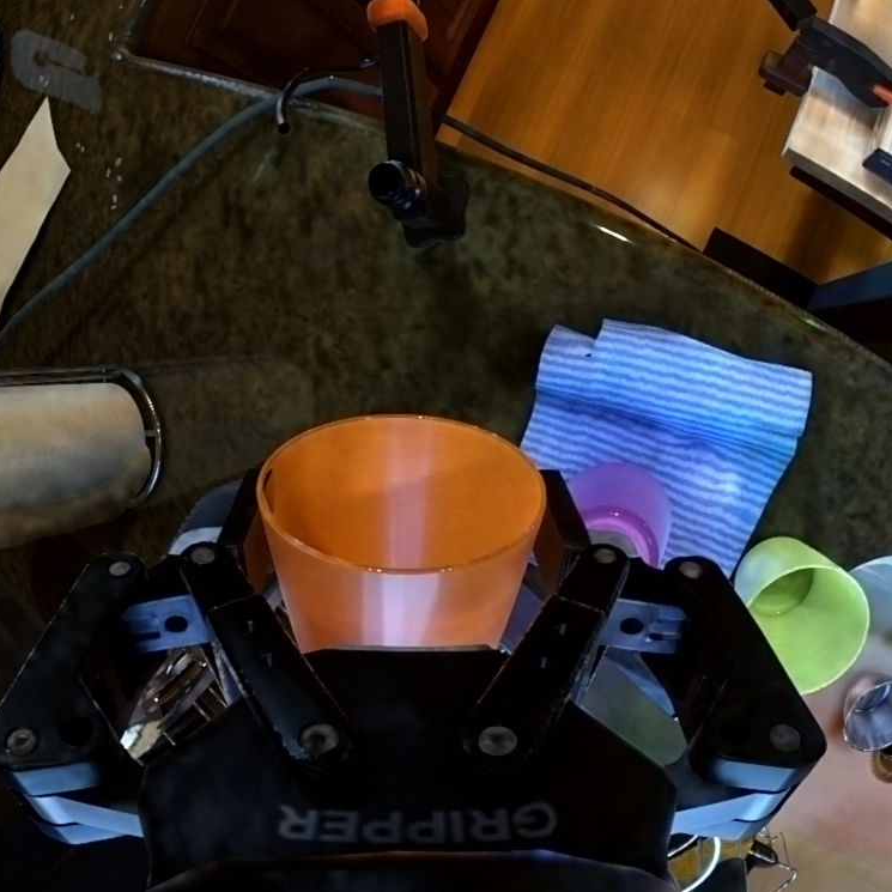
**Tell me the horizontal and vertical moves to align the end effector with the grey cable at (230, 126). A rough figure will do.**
To center the grey cable at (230, 126) on the tool axis, the gripper moves 13 centimetres left and 12 centimetres up.

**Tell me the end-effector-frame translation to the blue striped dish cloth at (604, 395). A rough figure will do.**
Using the gripper's own axes, the move from the fingertips to the blue striped dish cloth at (604, 395) is 12 centimetres right, 4 centimetres down and 15 centimetres forward.

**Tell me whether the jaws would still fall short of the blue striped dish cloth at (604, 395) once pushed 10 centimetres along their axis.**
Yes.

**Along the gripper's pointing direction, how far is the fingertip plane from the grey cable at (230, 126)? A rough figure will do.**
The gripper's remaining advance to be level with the grey cable at (230, 126) is 32 centimetres.

